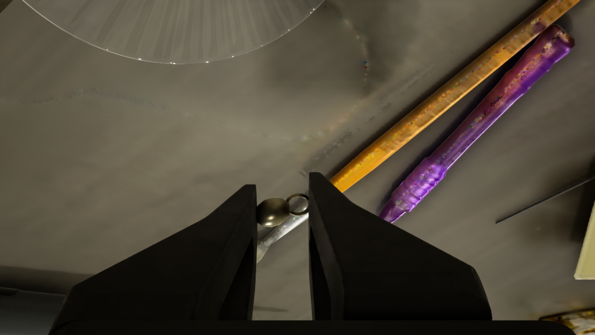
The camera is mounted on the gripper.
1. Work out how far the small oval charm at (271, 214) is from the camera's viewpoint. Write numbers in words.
one hundred sixty millimetres
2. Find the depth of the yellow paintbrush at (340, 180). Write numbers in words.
two hundred fifty-six millimetres
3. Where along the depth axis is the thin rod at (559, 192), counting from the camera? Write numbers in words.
two hundred sixty-four millimetres
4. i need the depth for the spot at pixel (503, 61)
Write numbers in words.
two hundred twenty-five millimetres
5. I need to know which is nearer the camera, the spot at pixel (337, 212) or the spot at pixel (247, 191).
the spot at pixel (337, 212)
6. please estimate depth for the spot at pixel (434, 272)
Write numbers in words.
eighty-seven millimetres
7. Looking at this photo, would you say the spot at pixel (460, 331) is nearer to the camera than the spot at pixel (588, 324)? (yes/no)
yes
